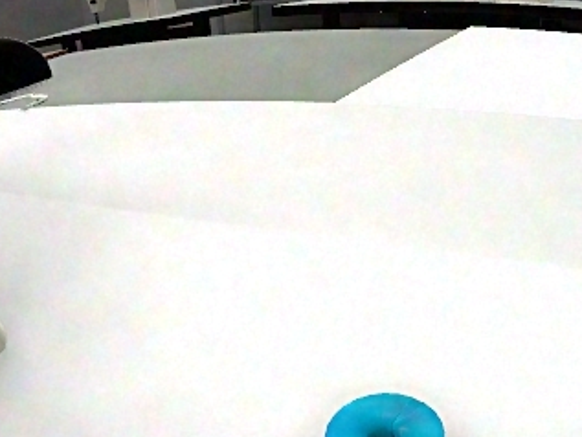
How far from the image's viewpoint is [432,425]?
83mm

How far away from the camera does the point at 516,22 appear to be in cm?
151.1

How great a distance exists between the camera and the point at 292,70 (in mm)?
544

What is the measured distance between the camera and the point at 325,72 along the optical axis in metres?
0.516

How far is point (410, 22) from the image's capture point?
168.6cm

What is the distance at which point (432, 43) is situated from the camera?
665mm

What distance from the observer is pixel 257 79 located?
1.694 feet

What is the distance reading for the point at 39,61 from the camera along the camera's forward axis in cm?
78.6

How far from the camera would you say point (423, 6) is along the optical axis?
153.2cm
